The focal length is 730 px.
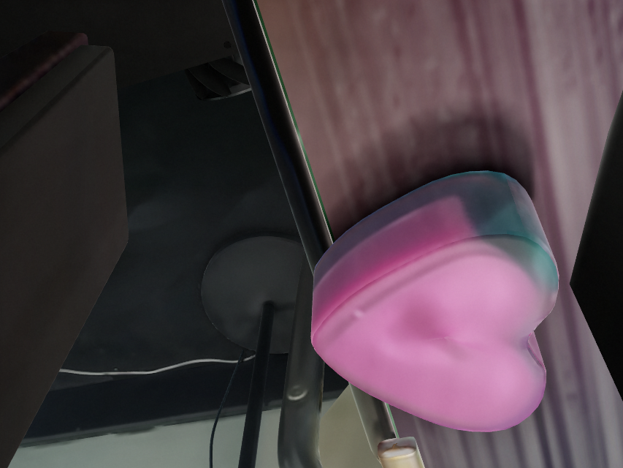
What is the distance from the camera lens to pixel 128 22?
38.46 inches

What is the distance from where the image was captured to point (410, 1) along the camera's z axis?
0.13m

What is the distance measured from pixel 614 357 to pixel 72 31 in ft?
3.36

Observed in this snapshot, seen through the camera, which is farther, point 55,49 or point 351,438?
point 351,438

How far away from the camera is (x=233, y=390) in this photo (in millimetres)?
1499

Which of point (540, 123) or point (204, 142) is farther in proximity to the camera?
point (204, 142)

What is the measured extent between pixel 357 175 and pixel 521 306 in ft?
0.13

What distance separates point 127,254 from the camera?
1471 mm

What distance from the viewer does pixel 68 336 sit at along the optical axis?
0.214 ft

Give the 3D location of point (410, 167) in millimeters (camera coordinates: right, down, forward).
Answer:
(19, -13, 142)

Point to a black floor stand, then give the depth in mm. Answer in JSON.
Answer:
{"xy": [237, 278], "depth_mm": 1454}

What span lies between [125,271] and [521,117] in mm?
1423

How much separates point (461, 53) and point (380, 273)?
0.138 feet

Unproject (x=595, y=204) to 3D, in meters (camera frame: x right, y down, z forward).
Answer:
(0.030, -0.003, 0.076)

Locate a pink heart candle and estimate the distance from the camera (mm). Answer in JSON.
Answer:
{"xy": [489, 270], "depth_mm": 124}

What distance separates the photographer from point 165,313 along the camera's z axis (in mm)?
1537

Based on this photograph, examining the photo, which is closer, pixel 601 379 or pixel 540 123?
pixel 540 123

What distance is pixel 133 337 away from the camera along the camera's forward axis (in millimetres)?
1574

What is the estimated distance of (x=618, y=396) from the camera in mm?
167
